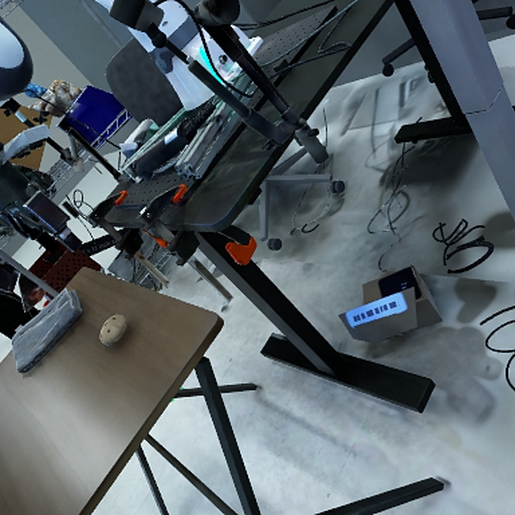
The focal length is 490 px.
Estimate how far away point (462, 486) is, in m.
1.024
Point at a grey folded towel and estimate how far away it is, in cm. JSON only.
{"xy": [27, 352], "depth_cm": 99.7}
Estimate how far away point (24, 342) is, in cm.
103.1
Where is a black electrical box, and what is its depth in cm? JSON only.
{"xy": [146, 169], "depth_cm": 104.3}
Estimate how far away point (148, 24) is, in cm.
57.1
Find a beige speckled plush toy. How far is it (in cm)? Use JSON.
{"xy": [110, 331], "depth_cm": 80.9}
